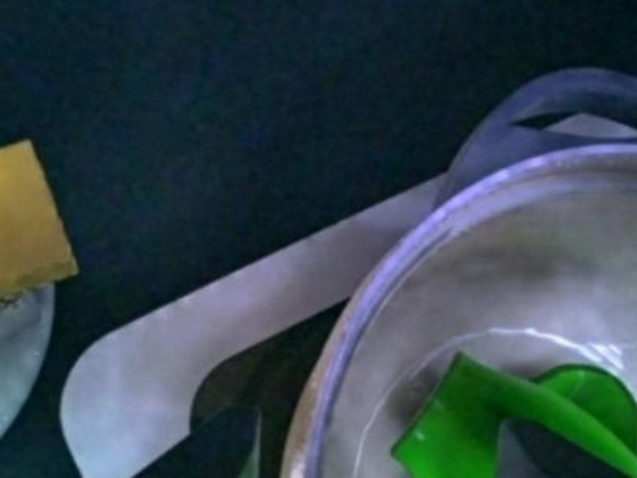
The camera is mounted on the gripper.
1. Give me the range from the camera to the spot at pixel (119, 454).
17.4 centimeters
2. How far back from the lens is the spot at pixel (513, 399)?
16.8 centimeters
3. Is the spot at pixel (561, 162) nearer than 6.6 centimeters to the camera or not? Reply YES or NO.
NO
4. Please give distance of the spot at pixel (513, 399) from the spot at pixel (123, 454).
7.6 centimeters
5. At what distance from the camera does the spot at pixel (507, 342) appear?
19.4 centimeters
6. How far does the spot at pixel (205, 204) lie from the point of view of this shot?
22.7 centimeters
